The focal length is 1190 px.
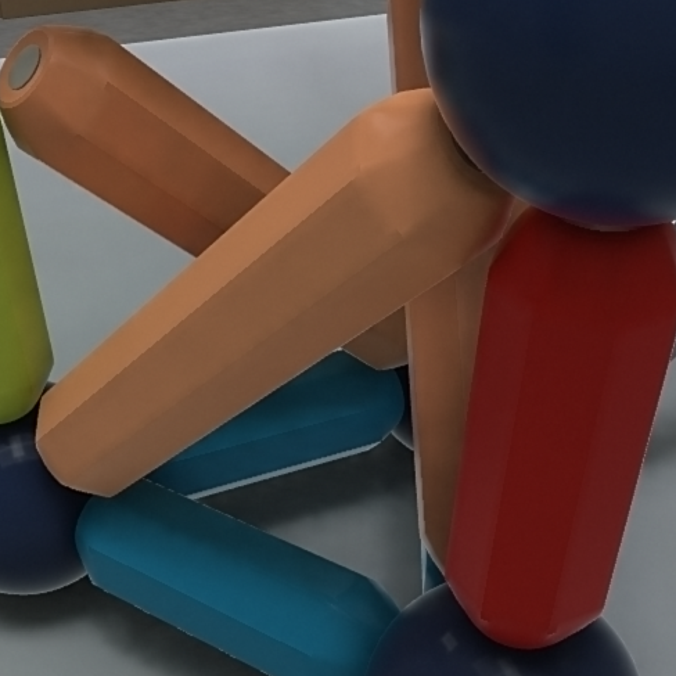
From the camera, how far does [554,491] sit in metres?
0.115

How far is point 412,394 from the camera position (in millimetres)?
154

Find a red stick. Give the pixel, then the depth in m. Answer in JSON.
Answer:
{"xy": [520, 561], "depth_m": 0.120}

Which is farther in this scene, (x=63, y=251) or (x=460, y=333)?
(x=63, y=251)

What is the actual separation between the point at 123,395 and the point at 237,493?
0.071 metres

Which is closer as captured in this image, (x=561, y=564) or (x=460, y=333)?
(x=561, y=564)

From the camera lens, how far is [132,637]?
0.581ft

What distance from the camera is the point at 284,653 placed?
0.149 metres

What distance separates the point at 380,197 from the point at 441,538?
0.051 m

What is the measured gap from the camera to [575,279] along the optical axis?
0.104 metres

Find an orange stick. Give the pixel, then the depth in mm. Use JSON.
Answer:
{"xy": [141, 159], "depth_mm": 150}

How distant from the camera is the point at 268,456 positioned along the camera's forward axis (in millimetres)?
191

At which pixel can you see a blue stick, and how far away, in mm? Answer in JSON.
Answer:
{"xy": [214, 600], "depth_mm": 154}

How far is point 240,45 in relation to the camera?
458mm

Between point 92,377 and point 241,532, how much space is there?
3.0 cm

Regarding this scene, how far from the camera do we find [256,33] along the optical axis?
1.546 feet

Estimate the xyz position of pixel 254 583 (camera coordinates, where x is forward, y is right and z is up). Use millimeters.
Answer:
(152, -11, -32)

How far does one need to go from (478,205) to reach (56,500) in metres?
0.086

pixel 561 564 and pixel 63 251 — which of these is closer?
pixel 561 564

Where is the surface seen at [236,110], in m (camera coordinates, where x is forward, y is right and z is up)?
(0.394, -0.033, 0.073)
